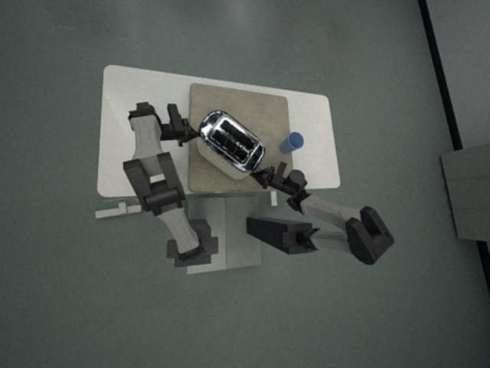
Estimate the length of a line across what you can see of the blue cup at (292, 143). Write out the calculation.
Physical size: about 11.7 cm
Opposite edges: (283, 153), (301, 135)
Size in pixels = sqrt((301 - 283)^2 + (153 - 135)^2) = 25 px
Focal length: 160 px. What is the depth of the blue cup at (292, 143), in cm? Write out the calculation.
Distance from the camera = focal length * physical size / size in pixels = 160 * 11.7 / 25 = 74.9 cm
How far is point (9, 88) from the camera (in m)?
1.22
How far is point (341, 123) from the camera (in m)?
2.04
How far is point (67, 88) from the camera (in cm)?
131.5
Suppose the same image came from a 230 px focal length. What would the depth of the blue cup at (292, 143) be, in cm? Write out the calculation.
Distance from the camera = focal length * physical size / size in pixels = 230 * 11.7 / 25 = 107.6 cm
